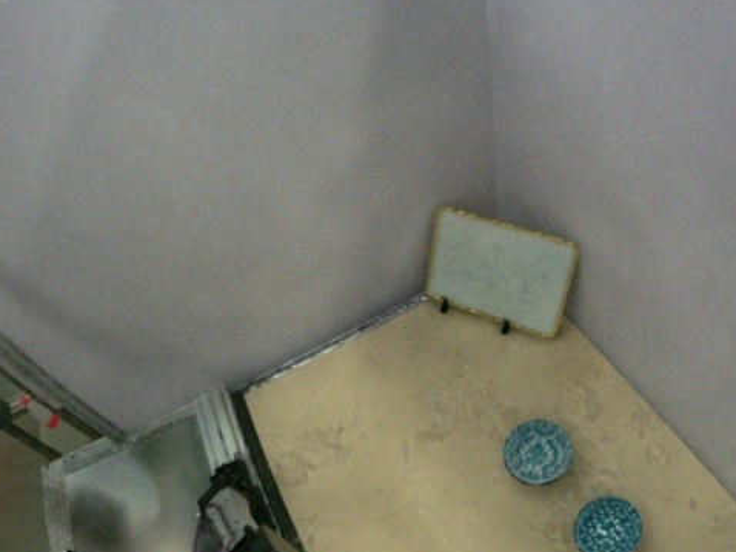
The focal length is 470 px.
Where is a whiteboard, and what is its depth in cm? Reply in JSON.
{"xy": [504, 286], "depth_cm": 97.0}
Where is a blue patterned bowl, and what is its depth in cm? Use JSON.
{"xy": [541, 449], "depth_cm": 77.4}
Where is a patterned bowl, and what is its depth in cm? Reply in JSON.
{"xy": [610, 535], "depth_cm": 65.0}
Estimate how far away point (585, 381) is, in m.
0.88
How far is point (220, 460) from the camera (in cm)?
84.8
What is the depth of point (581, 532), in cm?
65.6
